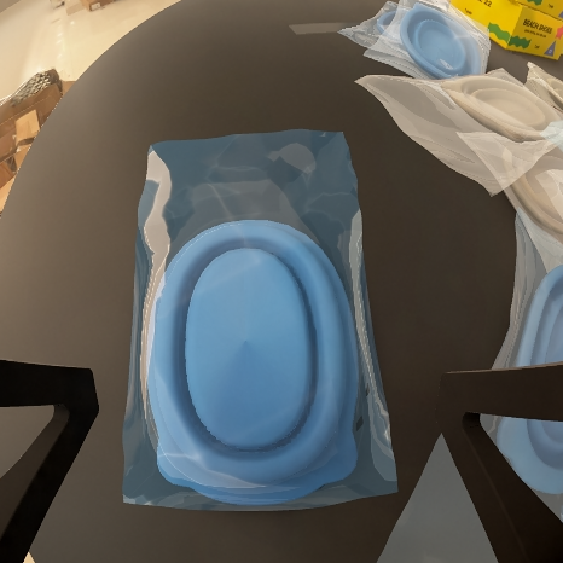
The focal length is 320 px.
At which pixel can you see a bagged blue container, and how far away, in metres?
(218, 338), 0.130 metres

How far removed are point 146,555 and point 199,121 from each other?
27.1cm

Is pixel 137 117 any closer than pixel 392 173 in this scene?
No

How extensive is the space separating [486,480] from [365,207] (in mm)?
152

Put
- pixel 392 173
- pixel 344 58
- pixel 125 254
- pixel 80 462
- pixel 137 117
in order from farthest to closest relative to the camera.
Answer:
pixel 344 58 → pixel 137 117 → pixel 392 173 → pixel 125 254 → pixel 80 462

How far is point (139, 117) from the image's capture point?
0.21 meters

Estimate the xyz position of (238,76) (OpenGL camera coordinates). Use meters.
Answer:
(-0.038, 0.177, -0.233)

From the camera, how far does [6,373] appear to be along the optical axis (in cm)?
4.5

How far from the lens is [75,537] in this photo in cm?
10.1

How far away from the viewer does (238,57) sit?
0.816ft

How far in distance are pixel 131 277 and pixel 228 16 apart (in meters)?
0.37

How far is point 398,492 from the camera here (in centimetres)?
11.5

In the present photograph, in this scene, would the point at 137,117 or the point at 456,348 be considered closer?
the point at 456,348

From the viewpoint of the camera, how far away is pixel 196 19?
303 mm

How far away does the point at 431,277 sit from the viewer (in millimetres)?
156

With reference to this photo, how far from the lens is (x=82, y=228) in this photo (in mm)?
171

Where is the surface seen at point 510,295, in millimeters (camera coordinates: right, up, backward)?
(133, -10, -151)

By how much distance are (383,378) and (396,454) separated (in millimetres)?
37
